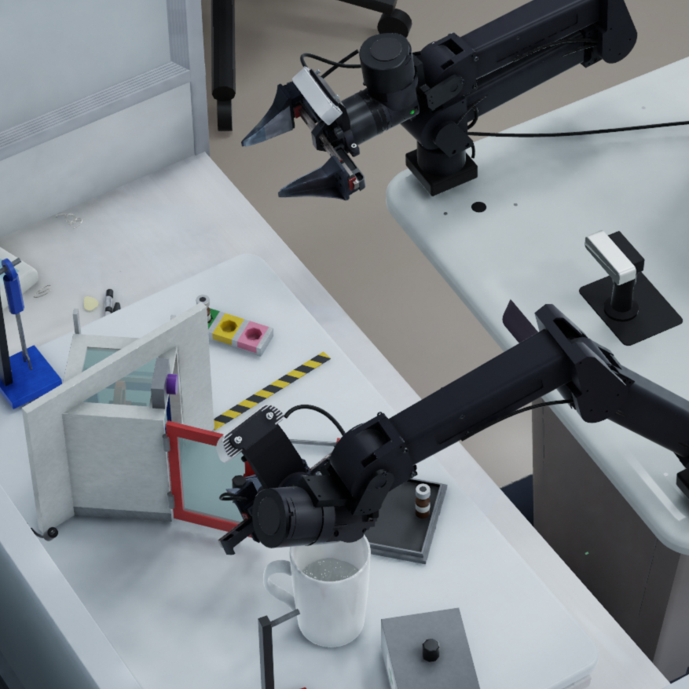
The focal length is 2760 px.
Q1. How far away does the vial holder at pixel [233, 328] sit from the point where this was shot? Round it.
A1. Maybe 3.3 metres.

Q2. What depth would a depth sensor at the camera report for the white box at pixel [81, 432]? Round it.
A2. Estimated at 3.0 metres.

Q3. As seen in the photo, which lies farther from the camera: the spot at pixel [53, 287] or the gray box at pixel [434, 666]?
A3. Farther: the spot at pixel [53, 287]

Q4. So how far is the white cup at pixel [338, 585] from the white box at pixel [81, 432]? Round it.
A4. Just about 0.3 metres.

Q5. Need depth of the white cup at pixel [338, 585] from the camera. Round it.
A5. Roughly 2.9 metres.

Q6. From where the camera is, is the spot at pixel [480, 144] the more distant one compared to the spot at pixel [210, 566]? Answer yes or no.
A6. yes

